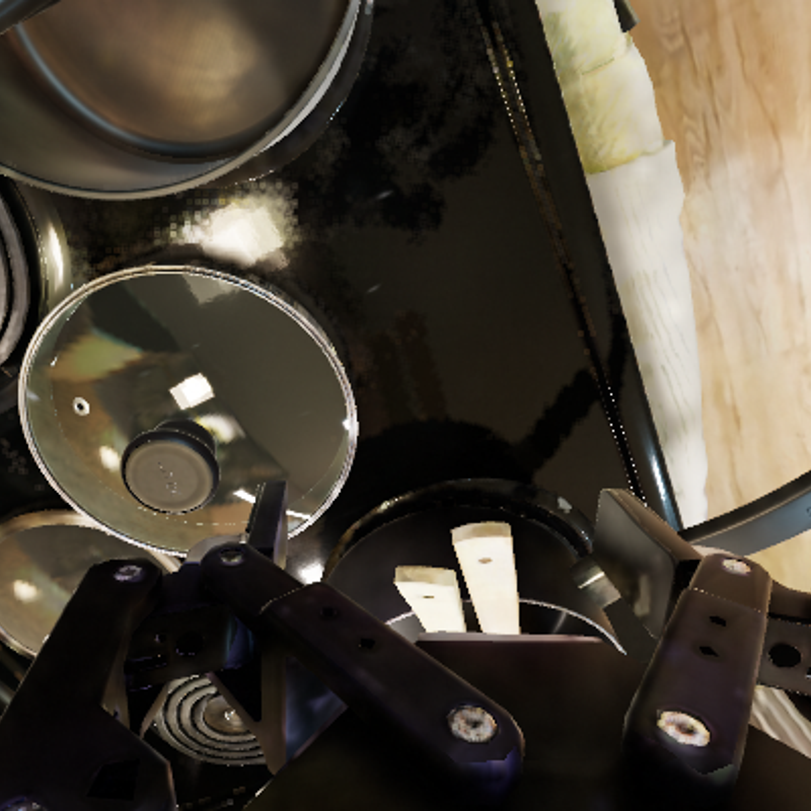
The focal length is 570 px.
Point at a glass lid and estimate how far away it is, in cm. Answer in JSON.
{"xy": [219, 410], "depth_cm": 32.5}
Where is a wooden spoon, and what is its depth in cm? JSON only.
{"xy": [436, 611], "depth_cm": 28.8}
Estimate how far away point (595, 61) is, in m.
0.345
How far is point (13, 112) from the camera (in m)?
0.234
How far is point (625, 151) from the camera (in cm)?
36.6
